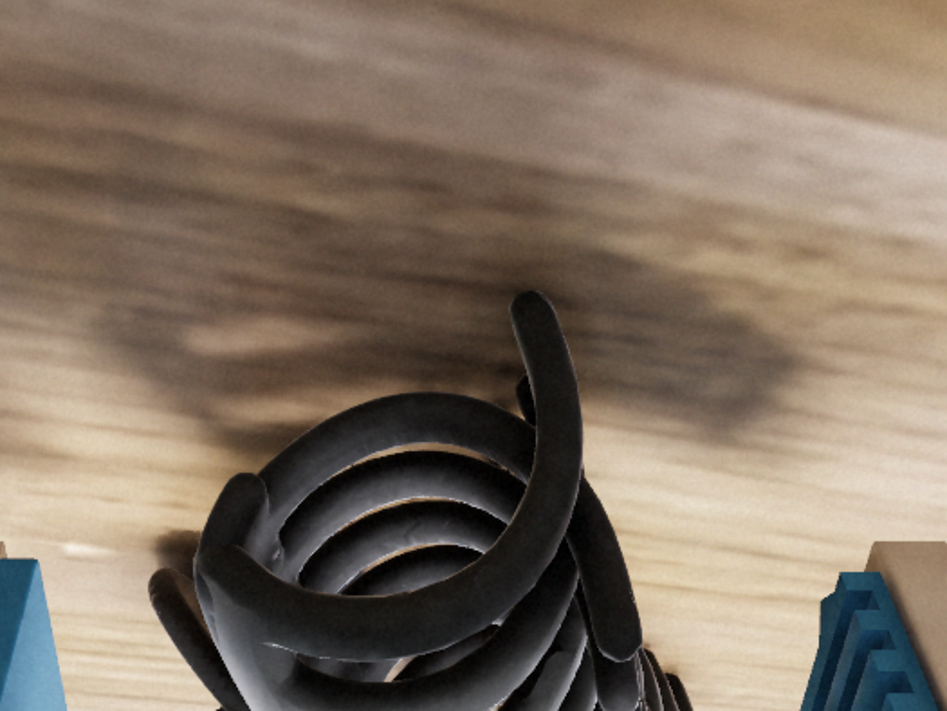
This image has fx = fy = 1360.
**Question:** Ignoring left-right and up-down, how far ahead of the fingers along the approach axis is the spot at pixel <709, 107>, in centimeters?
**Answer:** Approximately 0.5 cm.

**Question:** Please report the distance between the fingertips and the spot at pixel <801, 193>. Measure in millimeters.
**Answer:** Approximately 48 mm.

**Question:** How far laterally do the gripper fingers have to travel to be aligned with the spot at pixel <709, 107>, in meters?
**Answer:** 0.017 m to the right.

